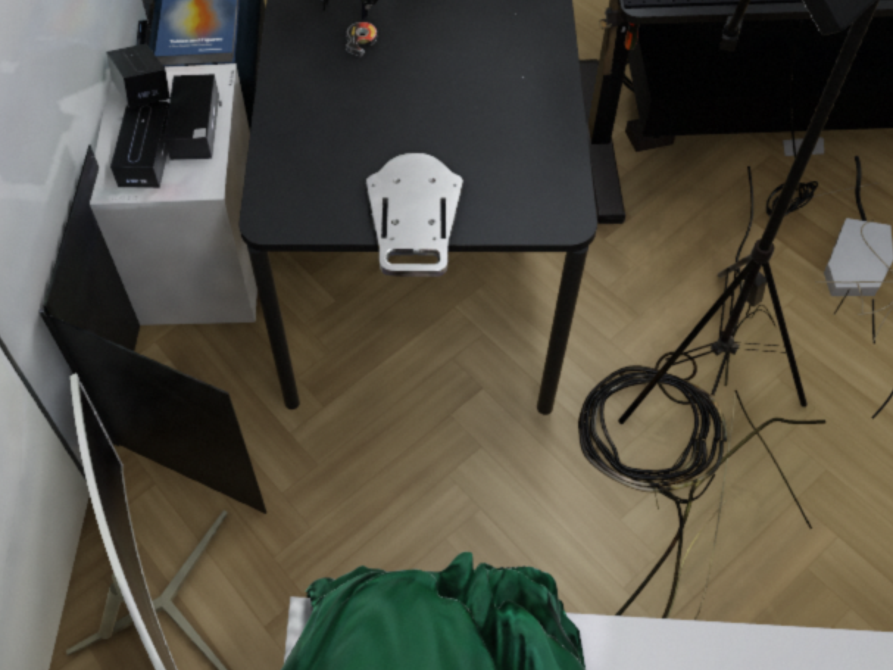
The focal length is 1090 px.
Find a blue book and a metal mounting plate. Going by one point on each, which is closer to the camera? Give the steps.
Blue book: at (205, 39), depth: about 282.0 cm
Metal mounting plate: at (424, 174), depth: about 216.0 cm
Compare the depths: 216.0 < 282.0
Answer: metal mounting plate
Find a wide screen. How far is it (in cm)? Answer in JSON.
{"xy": [127, 567], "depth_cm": 216.5}
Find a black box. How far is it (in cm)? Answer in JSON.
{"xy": [196, 94], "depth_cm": 255.9}
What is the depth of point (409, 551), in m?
2.50
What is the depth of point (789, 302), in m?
2.77
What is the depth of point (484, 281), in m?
2.90
